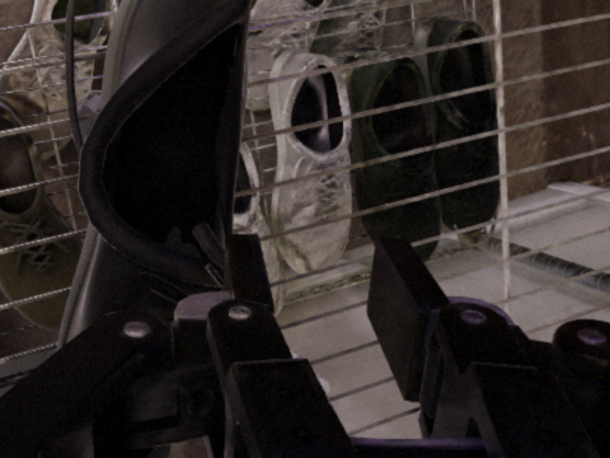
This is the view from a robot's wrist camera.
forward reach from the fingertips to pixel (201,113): 19.0 cm
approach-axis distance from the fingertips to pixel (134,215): 17.3 cm
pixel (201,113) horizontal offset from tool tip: left by 2.4 cm
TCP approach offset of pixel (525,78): 29.9 cm
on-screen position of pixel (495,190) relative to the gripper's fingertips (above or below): above
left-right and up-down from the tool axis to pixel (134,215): left by 5.8 cm, then down by 4.9 cm
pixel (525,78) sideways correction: right by 18.5 cm
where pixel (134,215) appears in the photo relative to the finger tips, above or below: above
